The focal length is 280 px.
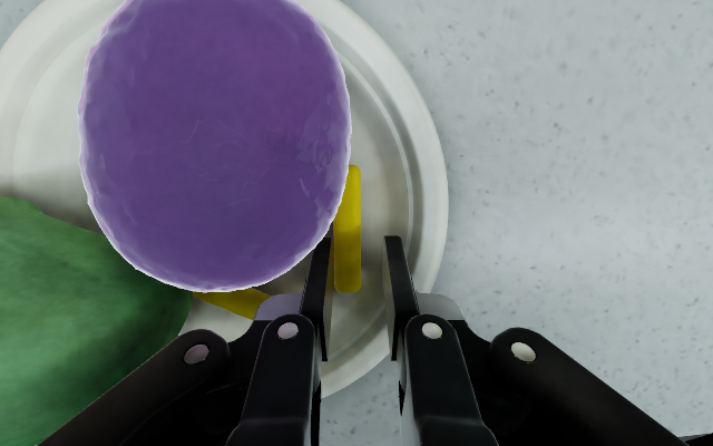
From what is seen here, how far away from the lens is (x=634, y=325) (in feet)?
0.437

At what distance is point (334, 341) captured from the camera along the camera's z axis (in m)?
0.122

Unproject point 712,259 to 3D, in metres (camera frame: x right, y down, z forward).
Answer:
(0.166, 0.017, 0.129)

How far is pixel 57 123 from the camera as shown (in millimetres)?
106

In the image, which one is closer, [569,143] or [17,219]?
[17,219]

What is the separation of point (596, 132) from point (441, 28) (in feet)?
0.266

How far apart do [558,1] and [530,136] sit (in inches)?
2.14

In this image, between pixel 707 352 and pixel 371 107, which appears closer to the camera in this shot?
pixel 371 107

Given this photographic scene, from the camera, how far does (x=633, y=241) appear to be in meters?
0.128

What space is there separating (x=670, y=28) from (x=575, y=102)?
4.7cm

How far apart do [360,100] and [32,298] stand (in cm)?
10.9

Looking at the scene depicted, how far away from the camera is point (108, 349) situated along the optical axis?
6.8 cm

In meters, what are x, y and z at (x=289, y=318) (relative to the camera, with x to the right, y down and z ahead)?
(-0.016, 0.023, 0.067)

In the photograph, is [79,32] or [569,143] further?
[569,143]

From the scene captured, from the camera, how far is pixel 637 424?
0.155 feet

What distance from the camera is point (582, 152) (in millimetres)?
122

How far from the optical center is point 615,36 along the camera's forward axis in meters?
0.116
